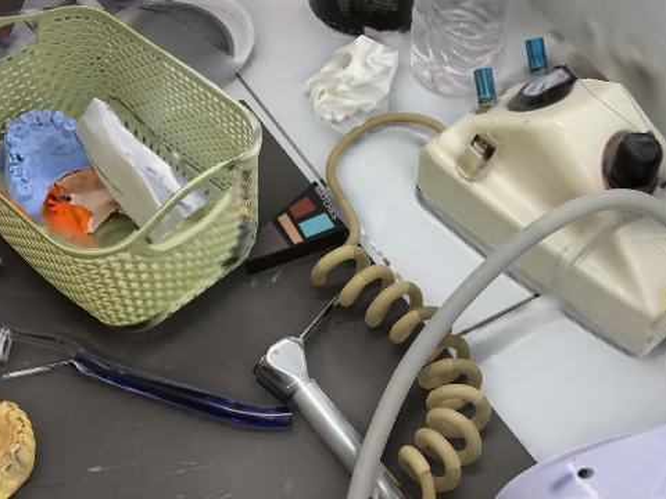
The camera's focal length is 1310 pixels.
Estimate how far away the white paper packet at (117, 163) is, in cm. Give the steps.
True size ≈ 3.0 cm
Opposite edges: (101, 180), (140, 141)
Size in the image = √((140 − 101)² + (180 − 141)²) = 55 px
Distance from the camera = focal length × true size ÷ size in the image = 1310 × 3.0 ÷ 55 = 71.5 cm
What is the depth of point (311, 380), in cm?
66.5
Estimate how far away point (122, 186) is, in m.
0.718
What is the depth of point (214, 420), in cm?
66.8
